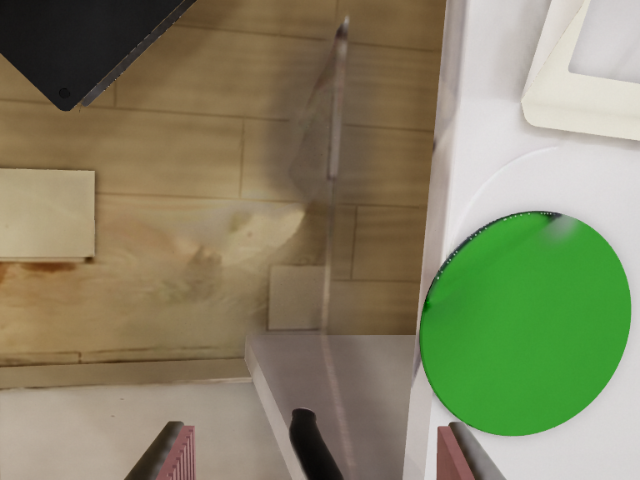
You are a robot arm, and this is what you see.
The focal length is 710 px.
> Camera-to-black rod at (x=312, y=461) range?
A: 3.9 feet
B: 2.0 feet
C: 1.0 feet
B
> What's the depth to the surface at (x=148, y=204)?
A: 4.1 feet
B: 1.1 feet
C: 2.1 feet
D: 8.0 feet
A
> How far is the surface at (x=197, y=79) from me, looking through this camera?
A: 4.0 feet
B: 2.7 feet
A
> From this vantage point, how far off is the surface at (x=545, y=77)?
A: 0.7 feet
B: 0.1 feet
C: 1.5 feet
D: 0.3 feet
C
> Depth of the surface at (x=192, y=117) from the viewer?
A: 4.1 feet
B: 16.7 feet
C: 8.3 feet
A
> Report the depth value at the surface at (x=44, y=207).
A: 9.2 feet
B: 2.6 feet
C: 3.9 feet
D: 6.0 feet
C
